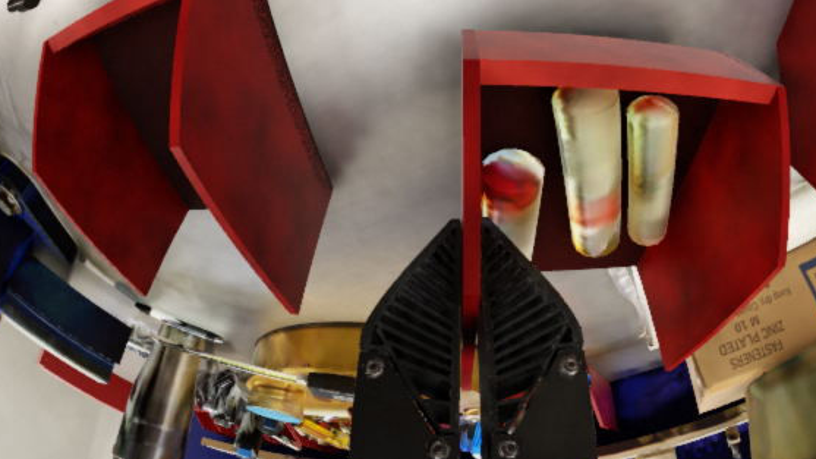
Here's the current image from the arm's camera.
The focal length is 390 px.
Input: How far to the left or right of where the gripper is pointing is the pale cylinder @ column 585, row 169, in mm?
Output: right 37 millimeters
Input: Project the fingertip-to-pale cylinder @ column 585, row 169 vector onto the approach axis: how long is it, in mm?
Output: roughly 12 millimeters
